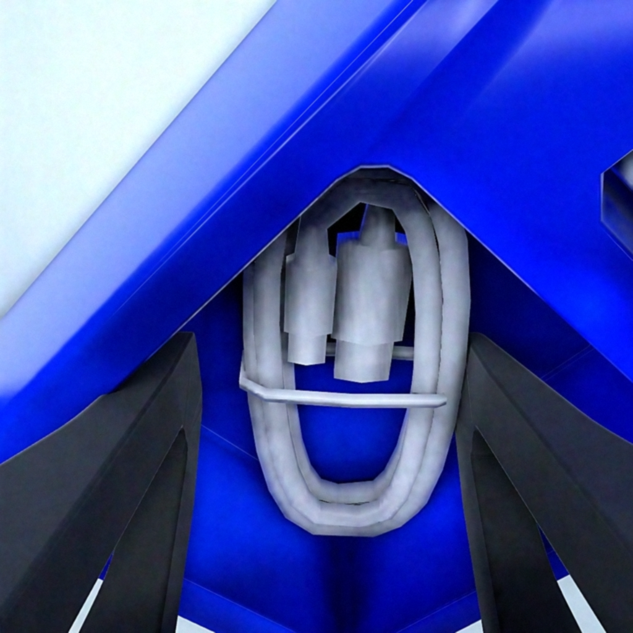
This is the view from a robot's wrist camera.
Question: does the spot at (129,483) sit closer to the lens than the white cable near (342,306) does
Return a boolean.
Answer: true

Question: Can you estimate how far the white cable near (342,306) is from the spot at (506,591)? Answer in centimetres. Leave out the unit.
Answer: 4.3

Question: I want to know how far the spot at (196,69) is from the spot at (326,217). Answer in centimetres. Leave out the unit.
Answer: 2.5

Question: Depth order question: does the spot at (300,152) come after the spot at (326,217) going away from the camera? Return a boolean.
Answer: false

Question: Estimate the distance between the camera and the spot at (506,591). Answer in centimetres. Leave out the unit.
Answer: 9.4

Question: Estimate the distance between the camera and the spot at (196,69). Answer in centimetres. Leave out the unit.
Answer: 9.4

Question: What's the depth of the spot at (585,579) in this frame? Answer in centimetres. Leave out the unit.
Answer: 6.5

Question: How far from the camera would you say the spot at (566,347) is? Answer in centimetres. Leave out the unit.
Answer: 11.7

